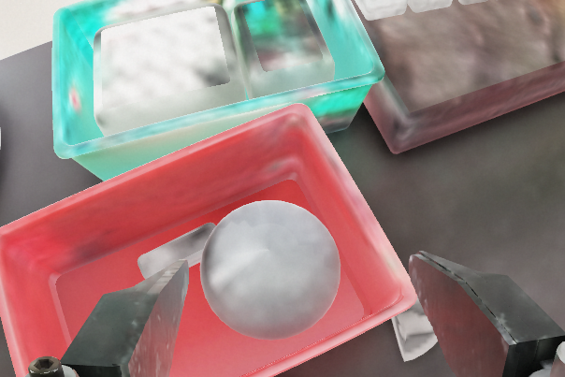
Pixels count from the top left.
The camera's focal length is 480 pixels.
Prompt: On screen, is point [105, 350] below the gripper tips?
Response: yes

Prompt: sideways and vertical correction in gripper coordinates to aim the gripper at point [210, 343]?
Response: 3.3 cm left, then 6.3 cm down

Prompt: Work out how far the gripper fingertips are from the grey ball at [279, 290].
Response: 3.3 cm

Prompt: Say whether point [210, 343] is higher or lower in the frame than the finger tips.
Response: lower

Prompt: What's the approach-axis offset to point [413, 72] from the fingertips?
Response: 10.3 cm

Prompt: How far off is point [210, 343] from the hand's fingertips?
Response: 9.2 cm

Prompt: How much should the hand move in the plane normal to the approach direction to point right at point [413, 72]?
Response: 6.2 cm right, then 5.3 cm up

